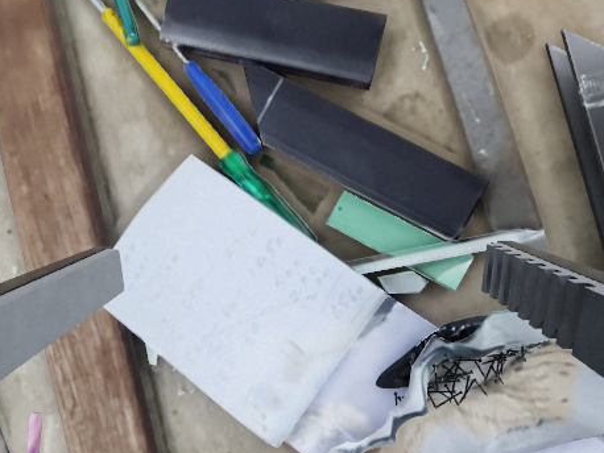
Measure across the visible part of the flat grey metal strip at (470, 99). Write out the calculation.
Real span ≈ 2.8 cm
Edge pixels: (453, 105), (501, 91)
Span in pixels = √((501 − 453)² + (105 − 91)²) = 50 px
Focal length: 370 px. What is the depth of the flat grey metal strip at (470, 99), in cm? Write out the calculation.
Distance from the camera = focal length × real span ÷ span in pixels = 370 × 2.8 ÷ 50 = 20.7 cm
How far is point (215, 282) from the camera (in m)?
0.210
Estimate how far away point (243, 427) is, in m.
0.230
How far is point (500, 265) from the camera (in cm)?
8.5
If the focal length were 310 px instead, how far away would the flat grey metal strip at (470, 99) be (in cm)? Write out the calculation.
Distance from the camera = focal length × real span ÷ span in pixels = 310 × 2.8 ÷ 50 = 17.4 cm
